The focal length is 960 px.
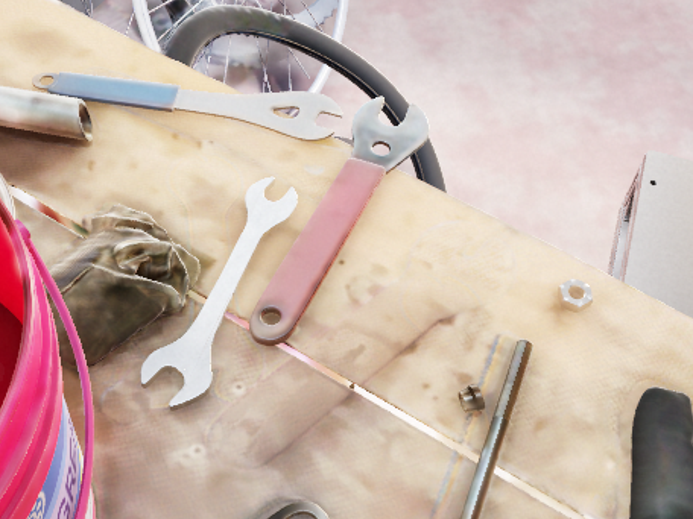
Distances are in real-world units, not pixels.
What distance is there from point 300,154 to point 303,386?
159mm

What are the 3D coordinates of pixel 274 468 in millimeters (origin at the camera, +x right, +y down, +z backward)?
(-36, 103, -475)

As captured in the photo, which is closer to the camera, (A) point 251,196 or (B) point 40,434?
(B) point 40,434

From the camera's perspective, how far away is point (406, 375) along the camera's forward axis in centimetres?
50.9

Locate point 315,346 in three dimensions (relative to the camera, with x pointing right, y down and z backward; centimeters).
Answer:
(-1.7, 4.7, -51.5)

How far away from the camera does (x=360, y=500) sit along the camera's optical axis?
46.8 cm

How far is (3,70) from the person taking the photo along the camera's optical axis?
617mm

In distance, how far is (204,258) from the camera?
0.543 metres

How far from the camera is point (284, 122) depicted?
60.1 cm

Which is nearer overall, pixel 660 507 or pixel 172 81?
pixel 660 507

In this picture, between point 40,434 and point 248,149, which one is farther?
point 248,149

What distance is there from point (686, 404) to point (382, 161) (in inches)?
8.64

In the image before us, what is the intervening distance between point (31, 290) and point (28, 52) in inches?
14.64

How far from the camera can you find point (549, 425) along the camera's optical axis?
1.632 feet

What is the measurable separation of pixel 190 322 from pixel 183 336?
0.013m

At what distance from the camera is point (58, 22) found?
0.645 metres

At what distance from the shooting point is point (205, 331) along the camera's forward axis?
20.04 inches

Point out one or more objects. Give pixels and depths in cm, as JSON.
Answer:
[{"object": "red handled cone wrench", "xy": [298, 281], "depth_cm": 52.9}, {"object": "black tyre", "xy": [243, 17], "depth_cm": 156.1}, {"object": "metal pipe", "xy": [78, 125], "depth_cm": 56.9}, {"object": "silver open end wrench", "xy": [263, 214], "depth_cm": 55.5}]
